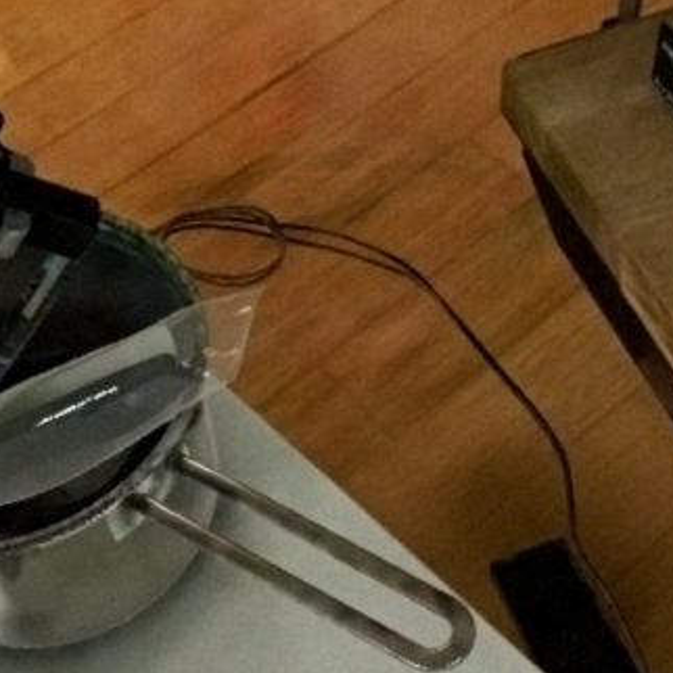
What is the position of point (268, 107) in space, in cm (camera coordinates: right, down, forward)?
(-9.4, -31.6, 173.8)

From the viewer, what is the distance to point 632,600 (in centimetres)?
129.2

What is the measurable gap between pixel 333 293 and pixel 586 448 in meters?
0.351

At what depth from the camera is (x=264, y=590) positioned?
0.541 meters

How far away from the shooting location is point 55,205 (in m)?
0.472

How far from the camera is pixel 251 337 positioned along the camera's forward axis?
150.9 cm

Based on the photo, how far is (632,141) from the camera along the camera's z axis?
655 millimetres

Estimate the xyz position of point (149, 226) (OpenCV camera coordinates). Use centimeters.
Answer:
(-24.2, -14.2, 162.3)

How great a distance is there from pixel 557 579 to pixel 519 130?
598 millimetres

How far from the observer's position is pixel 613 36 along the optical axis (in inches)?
27.66

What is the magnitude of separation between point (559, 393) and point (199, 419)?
0.978m

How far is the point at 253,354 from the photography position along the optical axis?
1495mm

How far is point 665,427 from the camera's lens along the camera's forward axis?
4.610 feet
